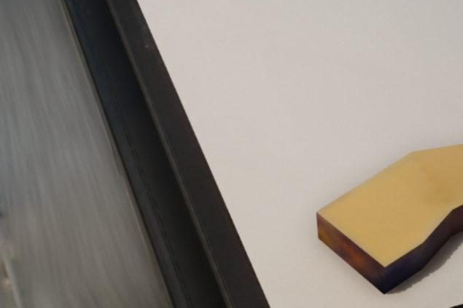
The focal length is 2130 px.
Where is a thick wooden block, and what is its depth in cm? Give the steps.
Pixel: (371, 217)
Edge pixels: (389, 165), (443, 246)
Apparent size = sqrt((443 - 389)**2 + (246 - 165)**2) = 97 px
True size ~ 3.2 cm
Distance = focal length * true size / apparent size = 2130 * 3.2 / 97 = 70.3 cm
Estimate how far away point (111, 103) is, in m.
0.76
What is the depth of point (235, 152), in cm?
71.8
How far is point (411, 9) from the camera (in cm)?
76.6
